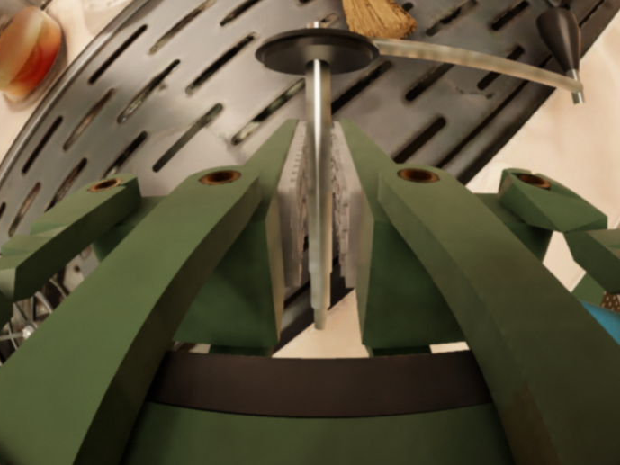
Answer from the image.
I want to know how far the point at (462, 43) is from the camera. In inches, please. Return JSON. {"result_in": 5.2}
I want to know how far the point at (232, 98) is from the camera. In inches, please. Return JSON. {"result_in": 5.4}
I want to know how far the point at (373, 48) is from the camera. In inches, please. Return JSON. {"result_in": 3.7}
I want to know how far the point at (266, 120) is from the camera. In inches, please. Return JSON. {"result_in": 5.4}
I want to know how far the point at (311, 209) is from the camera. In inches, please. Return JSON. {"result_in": 4.5}
